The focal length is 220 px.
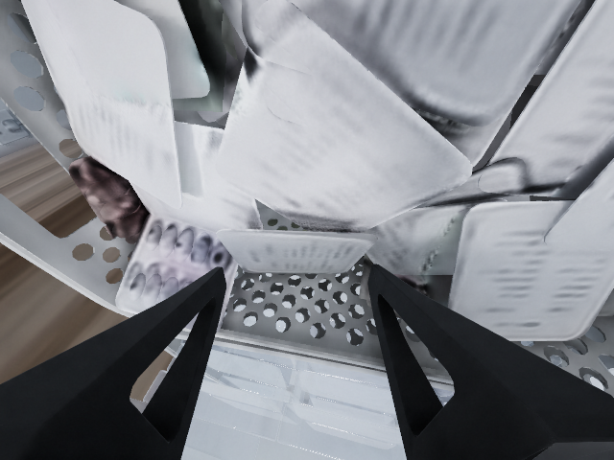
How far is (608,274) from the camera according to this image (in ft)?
0.286

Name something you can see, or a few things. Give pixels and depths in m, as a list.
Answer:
- white printed card (281, 244): 0.094 m
- clear case (373, 408): 0.116 m

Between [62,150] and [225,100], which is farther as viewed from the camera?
[62,150]

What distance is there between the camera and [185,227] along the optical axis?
131 millimetres

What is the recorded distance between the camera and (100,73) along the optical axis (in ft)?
0.245

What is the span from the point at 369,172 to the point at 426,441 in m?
0.083

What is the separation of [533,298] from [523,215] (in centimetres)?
4.2

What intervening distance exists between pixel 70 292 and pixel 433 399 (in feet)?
2.088

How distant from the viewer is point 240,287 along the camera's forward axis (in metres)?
0.143

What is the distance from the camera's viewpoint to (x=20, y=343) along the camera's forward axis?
1.240ft

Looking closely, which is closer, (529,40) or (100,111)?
(529,40)

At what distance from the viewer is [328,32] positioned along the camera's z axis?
0.154 ft

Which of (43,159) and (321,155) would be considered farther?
(43,159)

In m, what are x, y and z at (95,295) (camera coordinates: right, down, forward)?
(-0.115, 0.036, 0.120)

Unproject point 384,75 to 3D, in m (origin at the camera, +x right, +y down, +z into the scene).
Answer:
(0.018, -0.036, 0.050)

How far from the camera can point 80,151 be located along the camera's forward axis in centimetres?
65.1

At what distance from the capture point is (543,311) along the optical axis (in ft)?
0.313

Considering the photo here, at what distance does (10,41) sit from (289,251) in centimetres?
13.3
